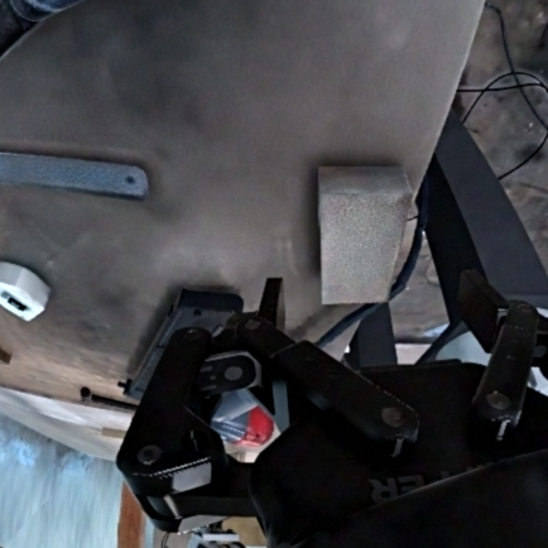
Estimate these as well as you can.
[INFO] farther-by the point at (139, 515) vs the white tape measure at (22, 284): 11 inches
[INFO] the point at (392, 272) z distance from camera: 10 inches
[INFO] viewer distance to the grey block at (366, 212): 8 inches
